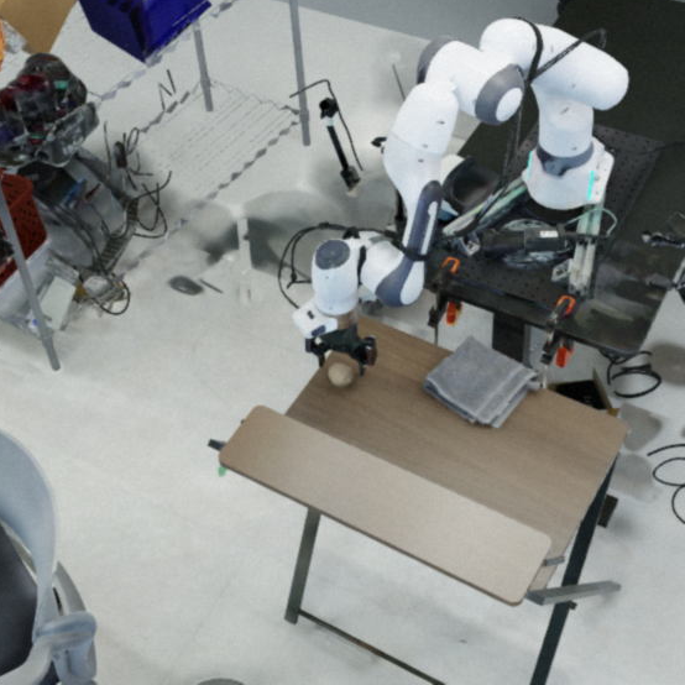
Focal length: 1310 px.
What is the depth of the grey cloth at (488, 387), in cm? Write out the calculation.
Actual size ≈ 17.9 cm
Endpoints: (444, 358), (516, 406)
Apparent size = √((516 - 444)² + (406 - 358)²) = 87 px
Distance from the camera = focal length · actual size / apparent size = 1310 · 17.9 / 87 = 269.5 cm
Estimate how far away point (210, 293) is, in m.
3.931
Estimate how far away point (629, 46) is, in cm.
334.6
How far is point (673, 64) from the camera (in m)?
3.279
